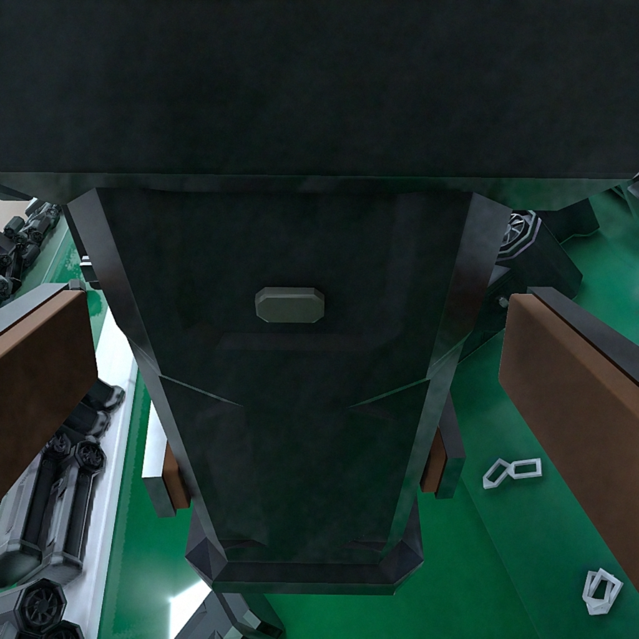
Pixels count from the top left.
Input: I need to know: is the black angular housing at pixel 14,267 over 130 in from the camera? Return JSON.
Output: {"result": false}
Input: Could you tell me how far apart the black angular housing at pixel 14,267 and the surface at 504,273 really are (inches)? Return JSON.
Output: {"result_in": 63.5}
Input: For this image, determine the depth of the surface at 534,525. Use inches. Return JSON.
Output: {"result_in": 11.3}
